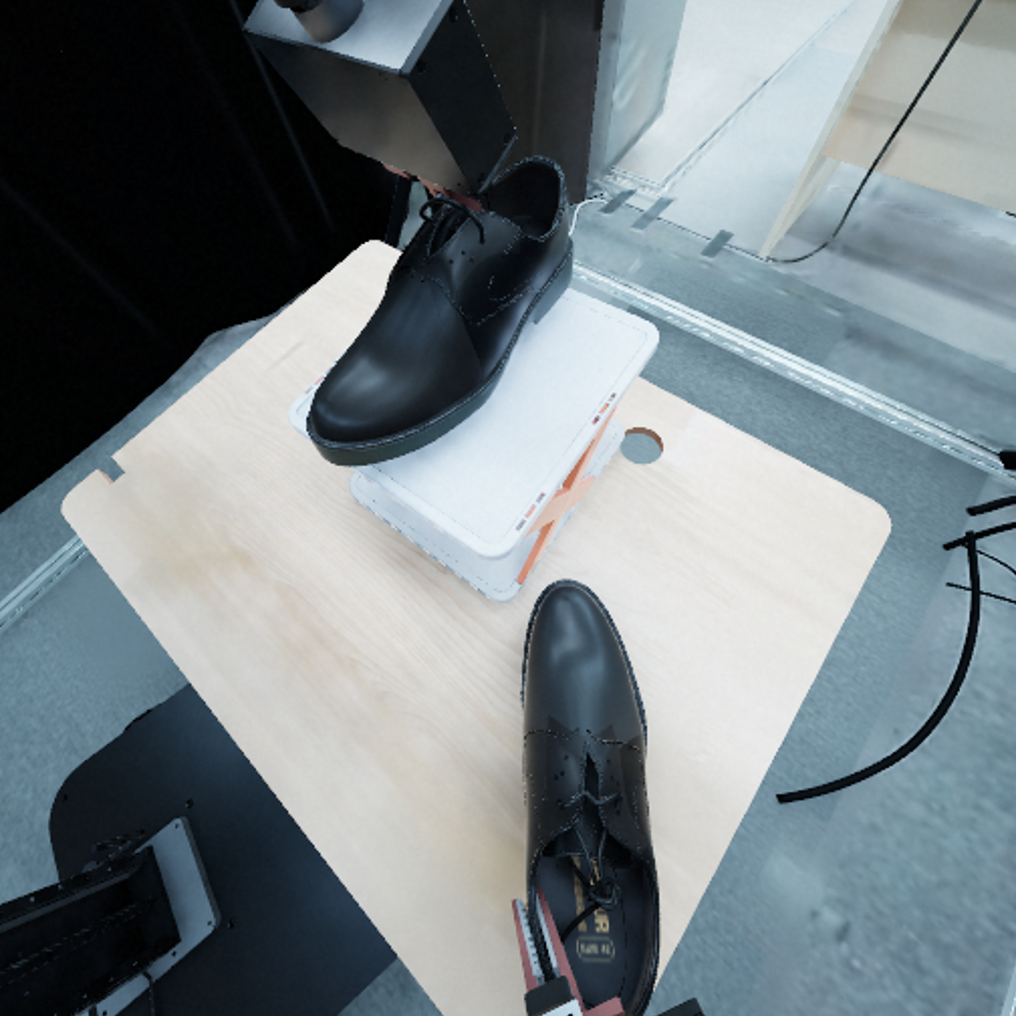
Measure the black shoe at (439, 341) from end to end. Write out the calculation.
Actual span ≈ 27.2 cm
Opposite edges: (369, 465), (546, 157)
Span in the image = √((546 - 369)² + (465 - 157)²) = 355 px
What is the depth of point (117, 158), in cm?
120.7
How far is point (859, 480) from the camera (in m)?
1.237
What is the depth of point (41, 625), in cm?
132.9
